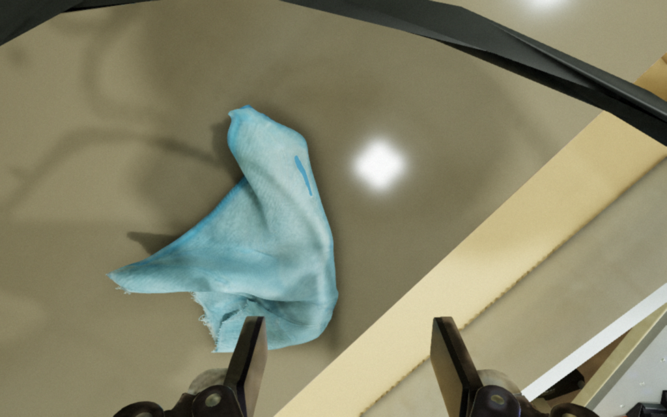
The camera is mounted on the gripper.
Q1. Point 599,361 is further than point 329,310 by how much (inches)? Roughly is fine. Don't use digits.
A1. Forty-five inches

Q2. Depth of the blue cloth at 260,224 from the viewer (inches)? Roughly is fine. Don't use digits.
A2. Ten inches

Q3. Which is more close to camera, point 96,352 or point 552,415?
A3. Point 552,415

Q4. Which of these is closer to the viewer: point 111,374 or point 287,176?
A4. Point 287,176

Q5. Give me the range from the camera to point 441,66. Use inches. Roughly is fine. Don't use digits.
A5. Nine inches

